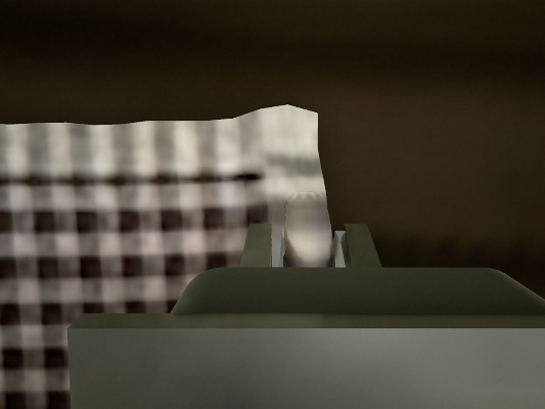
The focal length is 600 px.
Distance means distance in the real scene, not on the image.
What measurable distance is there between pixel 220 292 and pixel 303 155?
91mm

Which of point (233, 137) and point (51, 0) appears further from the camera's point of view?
point (51, 0)

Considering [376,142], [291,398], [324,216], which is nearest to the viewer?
[291,398]

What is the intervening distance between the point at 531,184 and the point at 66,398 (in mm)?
127

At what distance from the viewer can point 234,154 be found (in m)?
0.125

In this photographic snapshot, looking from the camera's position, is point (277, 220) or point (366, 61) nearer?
point (277, 220)

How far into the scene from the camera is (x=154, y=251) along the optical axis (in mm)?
128

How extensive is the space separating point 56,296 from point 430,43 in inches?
4.57

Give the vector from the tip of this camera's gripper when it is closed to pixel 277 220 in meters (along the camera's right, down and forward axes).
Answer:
(-0.006, -0.008, 0.005)

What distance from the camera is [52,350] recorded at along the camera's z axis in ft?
0.426

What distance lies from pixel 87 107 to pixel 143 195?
4.8 centimetres

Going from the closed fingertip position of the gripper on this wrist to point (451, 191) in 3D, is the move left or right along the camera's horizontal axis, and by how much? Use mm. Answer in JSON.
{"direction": "right", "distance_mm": 41}

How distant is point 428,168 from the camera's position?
160 mm

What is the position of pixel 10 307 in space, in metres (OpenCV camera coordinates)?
(-0.056, 0.022, 0.128)

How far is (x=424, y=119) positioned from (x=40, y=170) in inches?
3.87

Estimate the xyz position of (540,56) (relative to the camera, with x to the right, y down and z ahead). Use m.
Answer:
(0.074, -0.041, 0.163)

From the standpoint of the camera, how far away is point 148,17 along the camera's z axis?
16.5cm

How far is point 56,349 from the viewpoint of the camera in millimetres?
130

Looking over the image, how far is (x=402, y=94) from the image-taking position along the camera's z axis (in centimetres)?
16.2

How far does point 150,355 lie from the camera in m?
0.024

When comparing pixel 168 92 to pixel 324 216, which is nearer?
pixel 324 216

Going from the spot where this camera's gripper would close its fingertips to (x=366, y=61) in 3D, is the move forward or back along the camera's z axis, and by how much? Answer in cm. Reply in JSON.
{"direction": "forward", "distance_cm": 4.3}

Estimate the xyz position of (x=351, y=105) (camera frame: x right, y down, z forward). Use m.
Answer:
(0.021, -0.027, 0.162)

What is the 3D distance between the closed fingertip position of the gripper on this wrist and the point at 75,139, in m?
0.055

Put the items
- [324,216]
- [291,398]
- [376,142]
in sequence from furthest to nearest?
1. [376,142]
2. [324,216]
3. [291,398]

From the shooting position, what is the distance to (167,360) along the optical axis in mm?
24
